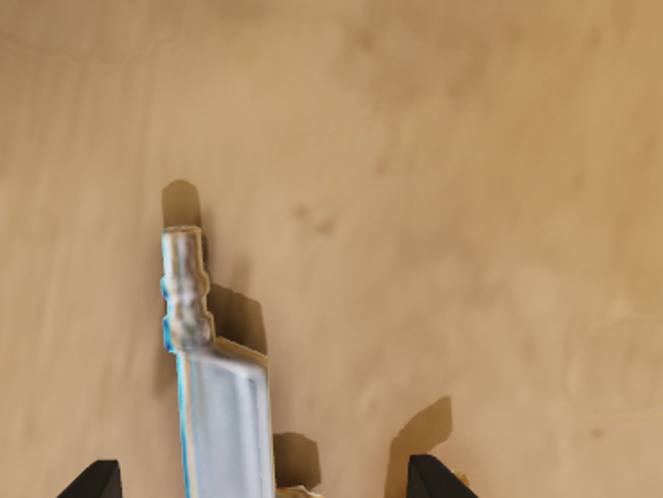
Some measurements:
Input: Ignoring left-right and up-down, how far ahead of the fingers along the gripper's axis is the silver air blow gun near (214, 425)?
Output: 72 mm.
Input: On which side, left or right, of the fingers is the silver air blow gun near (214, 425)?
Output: Left.
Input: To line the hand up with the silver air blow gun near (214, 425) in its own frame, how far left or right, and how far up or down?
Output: Left: 11 mm, then down: 45 mm.
